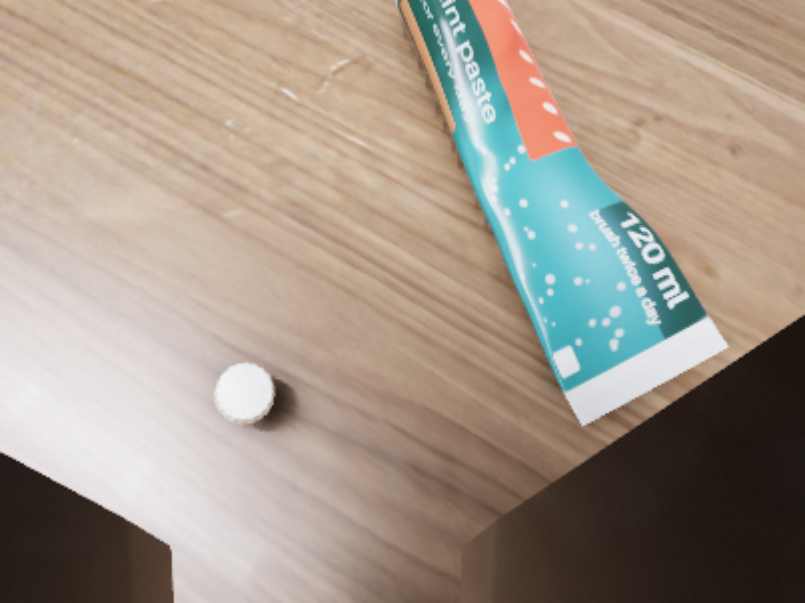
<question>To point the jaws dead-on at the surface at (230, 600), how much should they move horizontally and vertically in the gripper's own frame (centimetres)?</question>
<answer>2.5 cm left, 5.1 cm down.</answer>
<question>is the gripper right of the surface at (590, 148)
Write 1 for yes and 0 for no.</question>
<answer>0</answer>
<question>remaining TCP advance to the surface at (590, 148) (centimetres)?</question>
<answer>Approx. 14.0 cm.</answer>
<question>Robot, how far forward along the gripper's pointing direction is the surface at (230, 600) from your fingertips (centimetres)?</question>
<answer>Approx. 6.0 cm.</answer>
